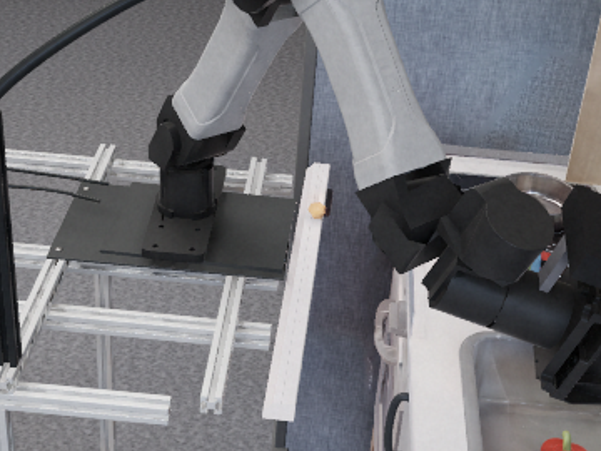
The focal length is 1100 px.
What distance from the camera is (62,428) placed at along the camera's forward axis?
6.148ft

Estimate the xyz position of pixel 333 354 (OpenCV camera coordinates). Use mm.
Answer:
(51, 204, 1734)

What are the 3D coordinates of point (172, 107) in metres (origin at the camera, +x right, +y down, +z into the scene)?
(-0.134, -0.123, 1.149)

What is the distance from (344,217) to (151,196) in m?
0.394

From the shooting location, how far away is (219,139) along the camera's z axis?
1172 mm

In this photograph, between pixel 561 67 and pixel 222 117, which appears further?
pixel 561 67

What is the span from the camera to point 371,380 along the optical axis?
1756mm

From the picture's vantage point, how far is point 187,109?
1128 mm

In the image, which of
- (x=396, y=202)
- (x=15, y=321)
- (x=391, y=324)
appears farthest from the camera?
(x=391, y=324)

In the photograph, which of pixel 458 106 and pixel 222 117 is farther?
pixel 458 106

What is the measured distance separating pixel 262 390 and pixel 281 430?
0.179 m

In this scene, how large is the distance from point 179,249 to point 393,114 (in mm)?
368

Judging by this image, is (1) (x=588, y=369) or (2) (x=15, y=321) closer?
(1) (x=588, y=369)

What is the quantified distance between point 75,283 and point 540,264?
1249mm

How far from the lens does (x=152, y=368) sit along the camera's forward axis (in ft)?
6.636

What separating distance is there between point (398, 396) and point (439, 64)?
0.519 metres

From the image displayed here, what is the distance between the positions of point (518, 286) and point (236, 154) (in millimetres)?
1905

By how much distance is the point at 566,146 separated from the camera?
4.967ft

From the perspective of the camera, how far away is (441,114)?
150.1 cm

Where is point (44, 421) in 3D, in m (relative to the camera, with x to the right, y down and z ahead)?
(-0.440, 0.337, 1.885)

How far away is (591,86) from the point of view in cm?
133.3

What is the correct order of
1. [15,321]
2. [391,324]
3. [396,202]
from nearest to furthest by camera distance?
[396,202] → [15,321] → [391,324]

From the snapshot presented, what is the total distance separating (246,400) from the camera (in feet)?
6.452
